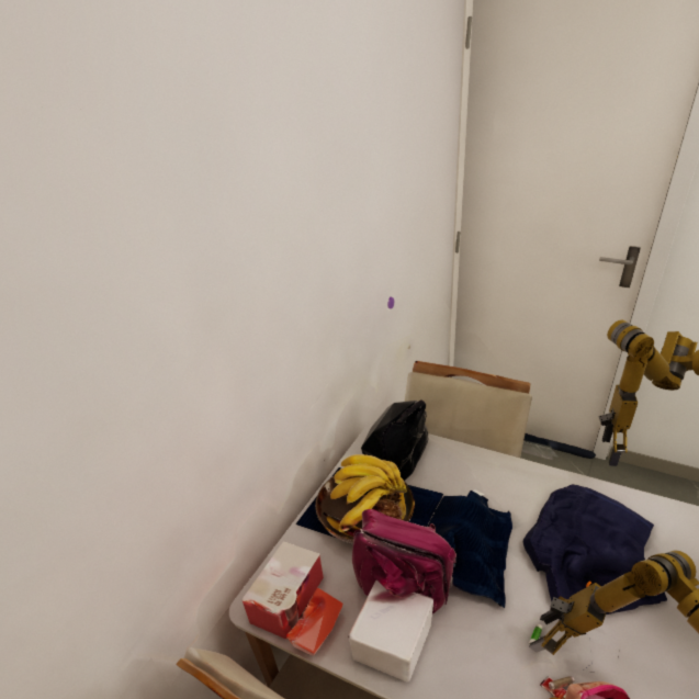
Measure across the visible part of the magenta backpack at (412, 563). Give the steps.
True size ~ 25.0 cm
Endpoints: (352, 549), (451, 573)
Apparent size = sqrt((451 - 352)**2 + (573 - 549)**2) = 102 px
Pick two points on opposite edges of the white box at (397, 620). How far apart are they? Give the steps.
True size ~ 15.0 cm
Endpoints: (362, 607), (421, 630)
Apparent size = sqrt((421 - 362)**2 + (630 - 607)**2) = 63 px
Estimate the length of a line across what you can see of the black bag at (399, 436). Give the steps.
True size ~ 23.0 cm
Endpoints: (385, 460), (423, 400)
Apparent size = sqrt((423 - 385)**2 + (460 - 400)**2) = 71 px
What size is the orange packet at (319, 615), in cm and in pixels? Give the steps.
True size ~ 14.8 cm
Endpoints: (298, 648), (332, 596)
Apparent size = sqrt((332 - 298)**2 + (648 - 596)**2) = 62 px
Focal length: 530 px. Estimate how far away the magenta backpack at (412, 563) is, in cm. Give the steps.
Depth = focal length * true size / apparent size = 530 * 25.0 / 102 = 129.9 cm
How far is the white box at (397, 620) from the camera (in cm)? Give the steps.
Depth = focal length * true size / apparent size = 530 * 15.0 / 63 = 126.2 cm
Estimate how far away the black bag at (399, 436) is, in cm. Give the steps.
Depth = focal length * true size / apparent size = 530 * 23.0 / 71 = 171.7 cm
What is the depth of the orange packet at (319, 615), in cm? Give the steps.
Depth = focal length * true size / apparent size = 530 * 14.8 / 62 = 126.5 cm
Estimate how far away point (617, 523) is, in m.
1.486
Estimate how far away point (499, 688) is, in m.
1.209
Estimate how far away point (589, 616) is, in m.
1.083
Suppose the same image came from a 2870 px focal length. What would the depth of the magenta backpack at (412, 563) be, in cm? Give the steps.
Depth = focal length * true size / apparent size = 2870 * 25.0 / 102 = 703.4 cm
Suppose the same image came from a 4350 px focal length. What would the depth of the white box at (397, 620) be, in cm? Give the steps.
Depth = focal length * true size / apparent size = 4350 * 15.0 / 63 = 1035.7 cm
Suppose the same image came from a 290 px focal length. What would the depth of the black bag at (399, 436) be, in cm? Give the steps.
Depth = focal length * true size / apparent size = 290 * 23.0 / 71 = 93.9 cm
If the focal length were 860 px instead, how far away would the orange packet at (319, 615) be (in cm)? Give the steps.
Depth = focal length * true size / apparent size = 860 * 14.8 / 62 = 205.3 cm
